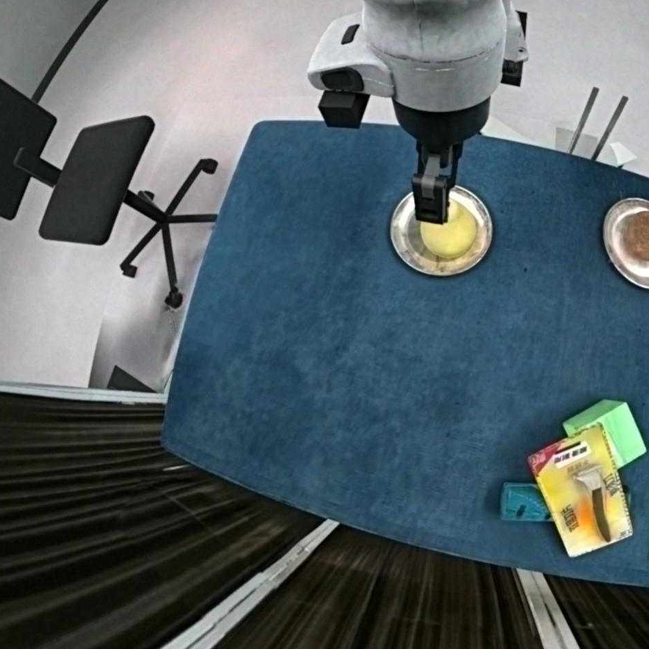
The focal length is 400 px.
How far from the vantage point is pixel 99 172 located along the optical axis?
1.062m

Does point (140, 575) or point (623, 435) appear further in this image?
point (140, 575)

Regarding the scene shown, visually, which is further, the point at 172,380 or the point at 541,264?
the point at 172,380

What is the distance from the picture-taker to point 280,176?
2.026 feet

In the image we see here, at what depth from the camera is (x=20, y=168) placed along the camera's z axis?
3.324 ft

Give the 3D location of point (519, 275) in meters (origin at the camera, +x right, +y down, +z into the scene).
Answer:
(0.255, -0.068, 0.481)

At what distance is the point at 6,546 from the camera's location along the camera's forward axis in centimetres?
28.8

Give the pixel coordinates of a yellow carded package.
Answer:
(601, 514)

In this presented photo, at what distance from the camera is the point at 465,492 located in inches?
17.88

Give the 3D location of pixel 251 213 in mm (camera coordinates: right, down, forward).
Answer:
(-119, -178, 621)

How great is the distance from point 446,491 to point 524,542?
0.131 metres

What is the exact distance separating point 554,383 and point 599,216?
251 millimetres

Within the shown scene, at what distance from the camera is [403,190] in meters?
0.550

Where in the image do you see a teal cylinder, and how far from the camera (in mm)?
(520, 496), 395 mm

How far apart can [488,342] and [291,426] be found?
28.8 centimetres

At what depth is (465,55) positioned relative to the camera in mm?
175

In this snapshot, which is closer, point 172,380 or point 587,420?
point 587,420

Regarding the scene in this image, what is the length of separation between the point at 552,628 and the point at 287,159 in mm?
823

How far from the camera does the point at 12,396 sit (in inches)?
24.67

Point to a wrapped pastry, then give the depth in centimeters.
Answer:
(635, 236), 40.9 centimeters
